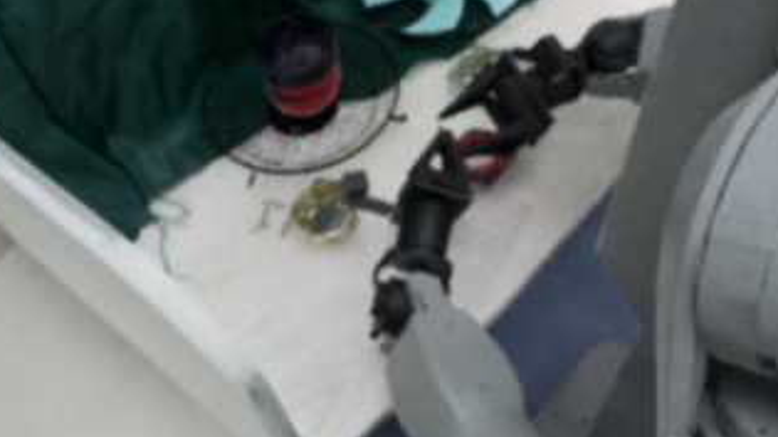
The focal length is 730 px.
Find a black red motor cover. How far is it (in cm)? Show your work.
Location: (312, 72)
Opposite edges: (290, 14), (305, 115)
Apparent size = sqrt((305 - 290)^2 + (115 - 14)^2) = 102 px
Real size ≈ 14.6 cm
Distance from the camera = focal length * real size / apparent size = 730 * 14.6 / 102 = 104.5 cm
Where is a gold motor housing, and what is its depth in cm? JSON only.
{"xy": [327, 191], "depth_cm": 102.4}
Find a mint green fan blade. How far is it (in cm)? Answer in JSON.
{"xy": [443, 16], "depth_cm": 111.0}
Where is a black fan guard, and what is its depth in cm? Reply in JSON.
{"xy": [297, 127], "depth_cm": 110.6}
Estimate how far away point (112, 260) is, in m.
0.496
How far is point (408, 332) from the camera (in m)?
0.715
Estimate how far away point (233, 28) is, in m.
1.124
